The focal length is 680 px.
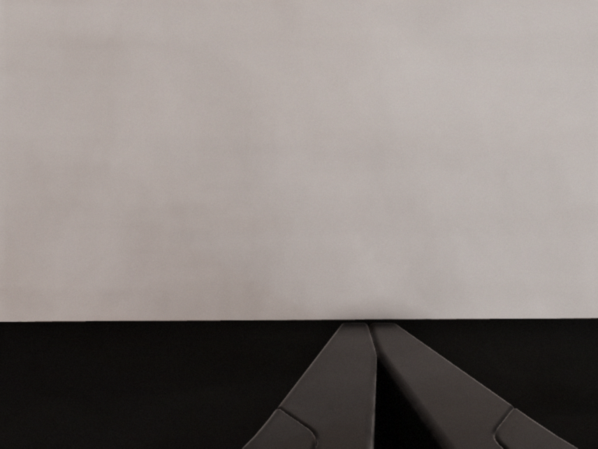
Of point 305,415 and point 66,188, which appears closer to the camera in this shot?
point 305,415

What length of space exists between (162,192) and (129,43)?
2.6cm

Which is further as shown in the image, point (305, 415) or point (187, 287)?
point (187, 287)

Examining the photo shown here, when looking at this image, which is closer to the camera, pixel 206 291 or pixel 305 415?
pixel 305 415

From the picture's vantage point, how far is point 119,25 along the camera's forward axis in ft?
0.378

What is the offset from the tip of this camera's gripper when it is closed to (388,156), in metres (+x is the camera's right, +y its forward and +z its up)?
(0.004, 0.001, 0.032)

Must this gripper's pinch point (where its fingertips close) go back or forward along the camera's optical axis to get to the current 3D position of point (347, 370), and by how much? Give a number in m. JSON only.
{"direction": "back", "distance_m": 0.024}

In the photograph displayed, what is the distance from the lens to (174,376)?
0.471 feet

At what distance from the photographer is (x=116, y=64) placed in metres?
0.114

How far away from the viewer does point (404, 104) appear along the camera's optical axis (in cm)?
11.4

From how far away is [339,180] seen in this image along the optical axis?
111mm

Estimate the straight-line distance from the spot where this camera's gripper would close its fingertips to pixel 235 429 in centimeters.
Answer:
4.7

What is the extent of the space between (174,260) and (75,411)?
0.056 metres

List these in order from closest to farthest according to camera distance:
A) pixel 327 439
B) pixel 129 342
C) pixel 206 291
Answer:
pixel 327 439
pixel 206 291
pixel 129 342

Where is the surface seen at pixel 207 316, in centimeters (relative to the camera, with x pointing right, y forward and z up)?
(-1.4, 10.6, -1.4)

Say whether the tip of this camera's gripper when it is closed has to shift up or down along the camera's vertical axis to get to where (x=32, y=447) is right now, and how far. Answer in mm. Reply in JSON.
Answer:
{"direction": "down", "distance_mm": 26}

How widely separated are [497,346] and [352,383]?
0.234 ft

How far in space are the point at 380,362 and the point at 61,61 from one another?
0.233ft

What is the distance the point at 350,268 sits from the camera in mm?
108

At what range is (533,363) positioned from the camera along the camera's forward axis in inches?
5.73

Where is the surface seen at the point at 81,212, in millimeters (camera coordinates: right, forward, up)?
(-35, 109, 2)

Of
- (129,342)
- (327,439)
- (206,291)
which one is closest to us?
(327,439)

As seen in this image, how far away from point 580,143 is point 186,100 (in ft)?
0.215

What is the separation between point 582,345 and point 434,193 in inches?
2.35

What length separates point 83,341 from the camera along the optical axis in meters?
0.142

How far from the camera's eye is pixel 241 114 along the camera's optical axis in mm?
113

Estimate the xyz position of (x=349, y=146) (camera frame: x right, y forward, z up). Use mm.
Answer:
(8, 112, 13)
